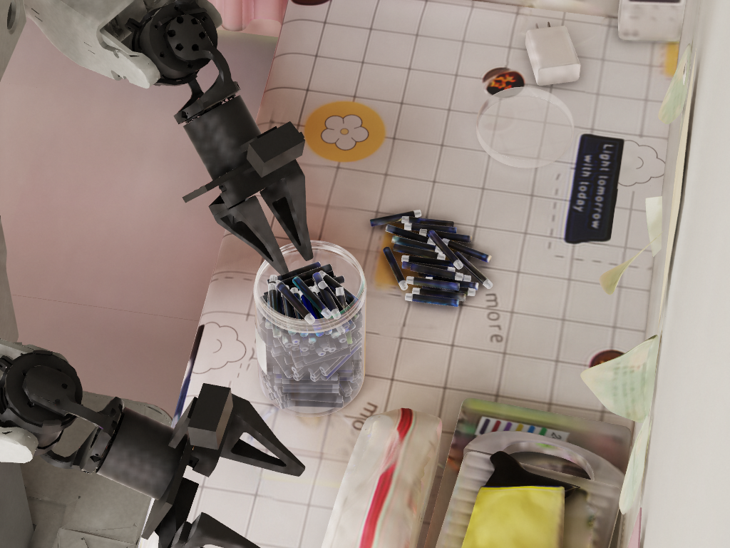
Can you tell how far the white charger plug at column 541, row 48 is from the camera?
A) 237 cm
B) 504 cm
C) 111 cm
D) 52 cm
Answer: A
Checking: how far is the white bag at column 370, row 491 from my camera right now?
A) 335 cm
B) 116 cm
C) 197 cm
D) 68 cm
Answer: C
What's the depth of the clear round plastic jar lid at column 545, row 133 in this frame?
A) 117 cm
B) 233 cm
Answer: B
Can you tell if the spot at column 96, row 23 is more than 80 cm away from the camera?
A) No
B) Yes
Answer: B
